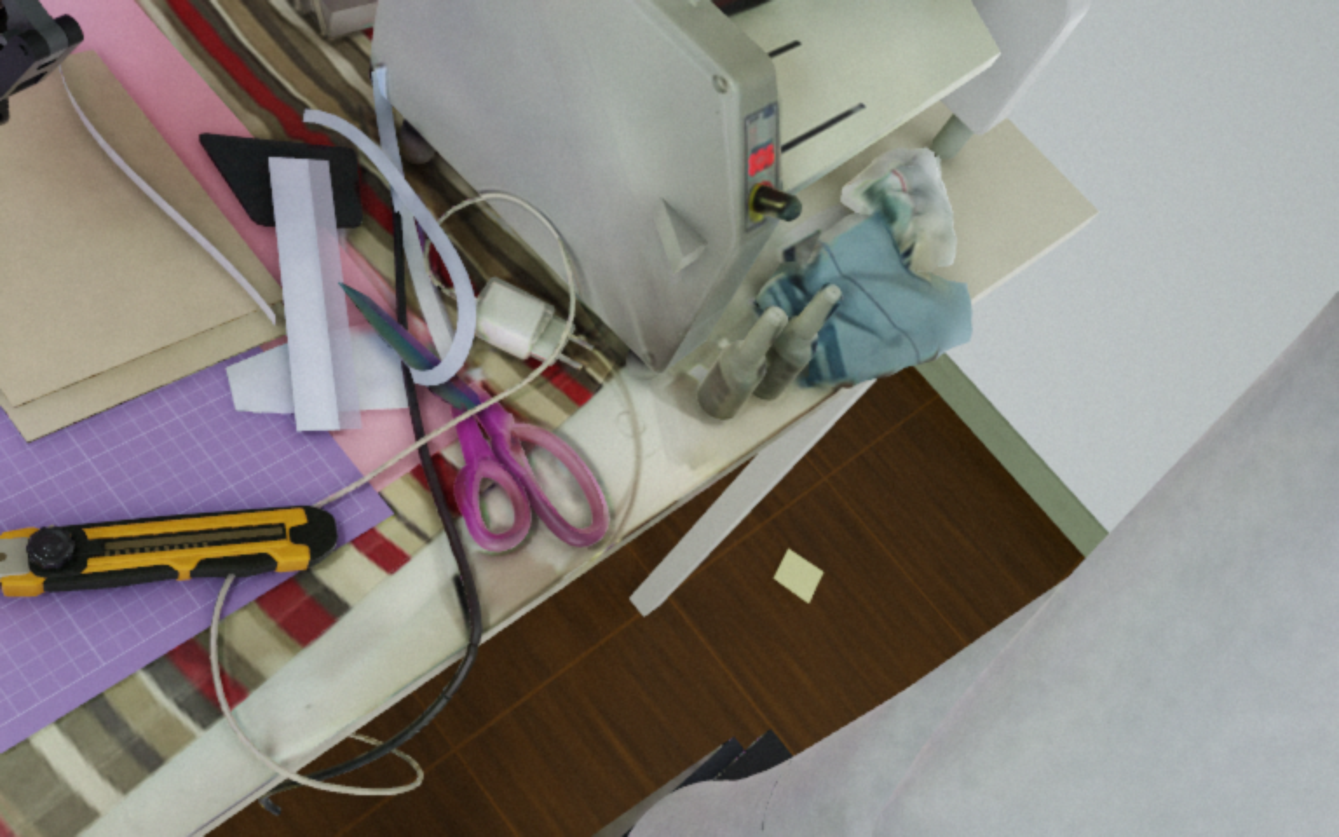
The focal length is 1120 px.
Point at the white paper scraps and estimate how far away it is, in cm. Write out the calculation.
Position in the image: (260, 375)
Endpoints: (230, 385), (290, 379)
Size in the image = √((290 - 230)² + (385 - 379)²) = 60 px
Physical size ≈ 3.3 cm
Distance from the camera = focal length · physical size / size in the image = 1120 · 3.3 / 60 = 61.6 cm
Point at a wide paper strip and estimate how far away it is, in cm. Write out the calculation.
Position in the image: (311, 182)
Endpoints: (284, 296), (343, 289)
Size in the image = √((343 - 284)² + (296 - 289)²) = 59 px
Physical size ≈ 3.4 cm
Distance from the camera = focal length · physical size / size in the image = 1120 · 3.4 / 59 = 64.5 cm
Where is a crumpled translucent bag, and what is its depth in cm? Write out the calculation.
Position in the image: (897, 196)
Endpoints: (871, 160), (955, 246)
Size in the image = √((955 - 871)² + (246 - 160)²) = 120 px
Physical size ≈ 9.8 cm
Distance from the camera = focal length · physical size / size in the image = 1120 · 9.8 / 120 = 91.5 cm
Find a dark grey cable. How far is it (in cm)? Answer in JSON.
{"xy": [450, 686], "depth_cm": 60.9}
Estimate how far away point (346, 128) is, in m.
0.690
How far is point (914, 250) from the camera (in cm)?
87.1
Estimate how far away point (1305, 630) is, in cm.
22.2
